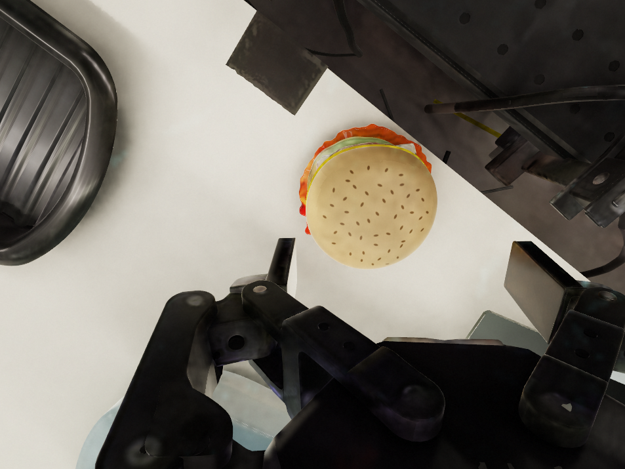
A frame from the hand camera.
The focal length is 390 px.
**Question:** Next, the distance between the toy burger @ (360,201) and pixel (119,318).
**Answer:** 20.9 centimetres.

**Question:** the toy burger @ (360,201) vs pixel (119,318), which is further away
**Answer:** Pixel (119,318).

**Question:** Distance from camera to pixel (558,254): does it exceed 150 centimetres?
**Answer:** No.

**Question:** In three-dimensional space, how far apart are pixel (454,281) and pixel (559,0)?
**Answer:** 16.7 centimetres.

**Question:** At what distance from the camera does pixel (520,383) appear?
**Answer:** 8.7 centimetres.

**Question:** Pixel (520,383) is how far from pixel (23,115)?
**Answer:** 29.4 centimetres.

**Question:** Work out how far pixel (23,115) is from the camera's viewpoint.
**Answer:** 24.1 centimetres.

